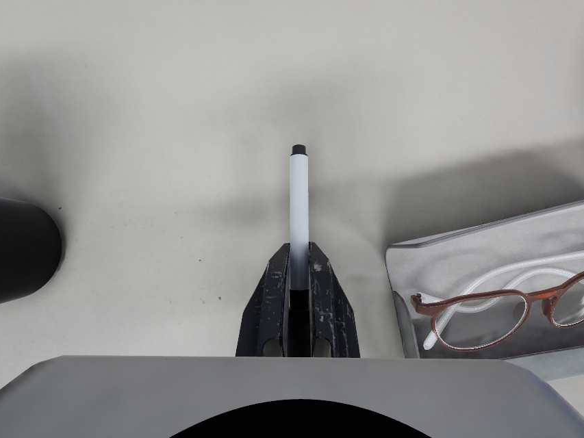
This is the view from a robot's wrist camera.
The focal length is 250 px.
The camera is separated from the point at (537, 106) by 159 mm.
The distance of the point at (303, 94) from the point at (556, 21) is about 181 mm.
In the real scene, the point at (157, 32) and the point at (448, 113) are separated by 203 mm, point to point.
The camera is separated from the point at (142, 282) by 165 mm.
Relative to the camera, the point at (556, 21) sits at a depth of 161 mm.
